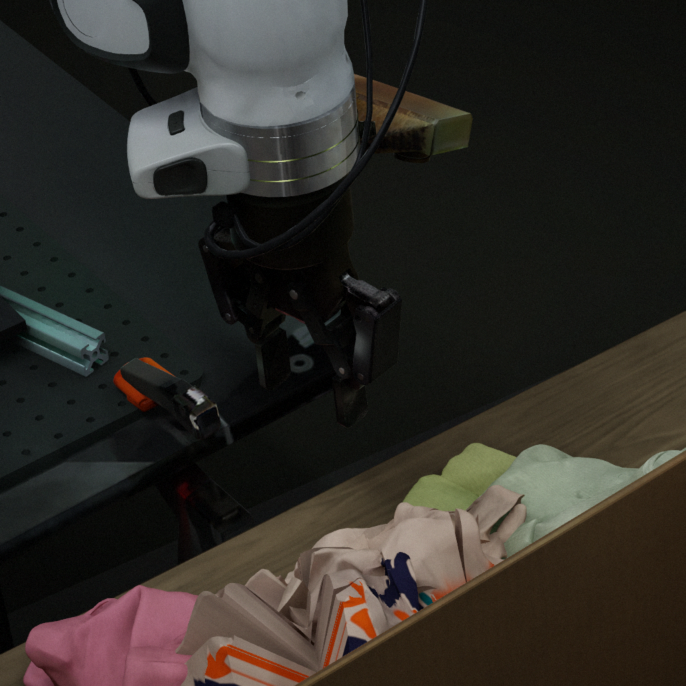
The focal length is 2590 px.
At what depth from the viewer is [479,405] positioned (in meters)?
2.892

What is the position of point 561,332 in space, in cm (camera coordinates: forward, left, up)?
(298.5, -25.3, 1.2)

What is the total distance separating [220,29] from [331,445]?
59.24 inches

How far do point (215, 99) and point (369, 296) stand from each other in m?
0.151

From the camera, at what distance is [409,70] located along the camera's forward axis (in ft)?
4.648

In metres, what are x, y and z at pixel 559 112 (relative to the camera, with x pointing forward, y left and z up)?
(3.352, -0.280, 0.298)

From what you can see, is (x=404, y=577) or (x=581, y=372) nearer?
(x=404, y=577)

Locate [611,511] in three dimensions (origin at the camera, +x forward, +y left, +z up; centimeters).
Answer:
(132.5, -13.8, -8.6)

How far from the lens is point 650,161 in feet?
10.651

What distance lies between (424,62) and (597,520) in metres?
2.206

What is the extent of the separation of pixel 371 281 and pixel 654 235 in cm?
34.7

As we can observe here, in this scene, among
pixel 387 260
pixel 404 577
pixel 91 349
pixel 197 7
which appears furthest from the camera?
pixel 387 260

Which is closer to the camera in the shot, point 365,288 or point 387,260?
point 365,288

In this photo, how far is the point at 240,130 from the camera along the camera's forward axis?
141.4 centimetres

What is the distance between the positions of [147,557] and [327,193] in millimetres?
1333

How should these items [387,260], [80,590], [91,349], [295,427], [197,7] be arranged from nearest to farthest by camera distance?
[197,7], [91,349], [80,590], [295,427], [387,260]

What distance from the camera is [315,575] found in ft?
5.114

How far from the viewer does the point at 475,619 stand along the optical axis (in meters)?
1.295

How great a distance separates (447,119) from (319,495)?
0.357 metres

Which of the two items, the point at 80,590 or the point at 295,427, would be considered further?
the point at 295,427

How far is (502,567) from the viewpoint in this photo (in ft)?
4.231

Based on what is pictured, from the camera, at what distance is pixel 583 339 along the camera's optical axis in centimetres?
297.2

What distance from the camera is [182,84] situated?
137.10 inches
